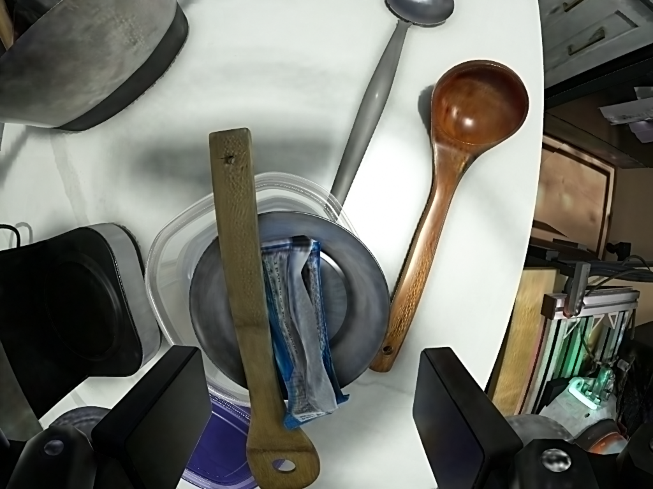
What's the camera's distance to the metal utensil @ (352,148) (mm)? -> 244 millimetres
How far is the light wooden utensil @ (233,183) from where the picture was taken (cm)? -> 17.6 centimetres
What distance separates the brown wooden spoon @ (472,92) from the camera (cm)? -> 21.6 centimetres
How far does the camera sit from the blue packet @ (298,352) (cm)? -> 19.3 centimetres
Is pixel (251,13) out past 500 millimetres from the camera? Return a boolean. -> false
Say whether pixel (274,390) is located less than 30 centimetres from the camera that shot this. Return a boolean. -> true
